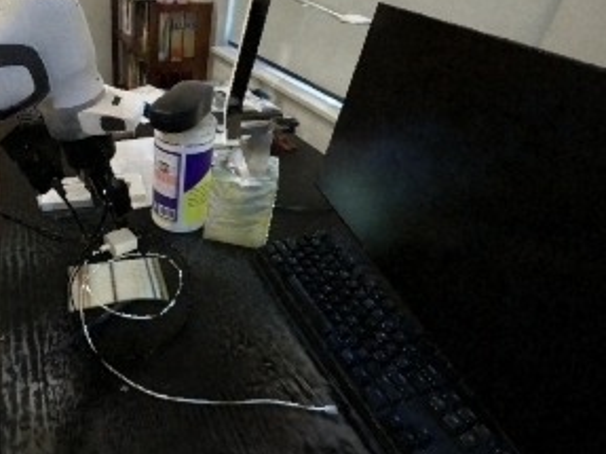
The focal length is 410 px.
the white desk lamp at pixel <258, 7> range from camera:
82.7 cm.
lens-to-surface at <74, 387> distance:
44.9 cm.
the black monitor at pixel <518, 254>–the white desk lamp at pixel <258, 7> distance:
66.9 cm.
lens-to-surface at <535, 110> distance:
43.6 cm.
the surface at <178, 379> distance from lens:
50.6 cm.
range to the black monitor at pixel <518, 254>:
46.0 cm.
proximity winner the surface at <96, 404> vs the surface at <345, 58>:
The surface at <96, 404>.
